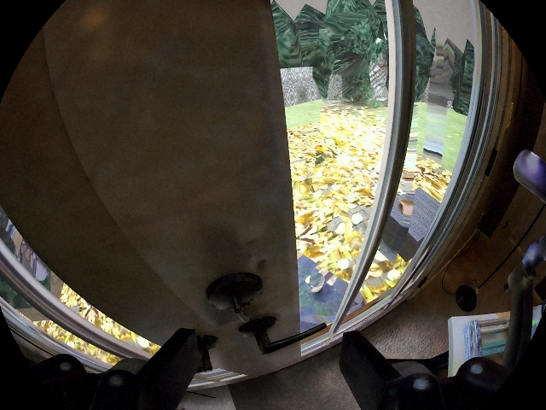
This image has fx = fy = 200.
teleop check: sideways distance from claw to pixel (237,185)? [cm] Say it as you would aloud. two centimetres to the left
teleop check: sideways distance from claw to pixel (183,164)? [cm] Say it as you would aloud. five centimetres to the left
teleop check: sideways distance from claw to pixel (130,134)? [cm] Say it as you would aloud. eight centimetres to the left
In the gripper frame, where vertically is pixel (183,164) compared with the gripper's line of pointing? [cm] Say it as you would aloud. nine centimetres up
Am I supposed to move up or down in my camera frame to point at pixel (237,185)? up
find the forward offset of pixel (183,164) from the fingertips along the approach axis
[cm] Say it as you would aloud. three centimetres
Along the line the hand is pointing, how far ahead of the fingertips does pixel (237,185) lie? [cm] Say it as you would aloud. six centimetres
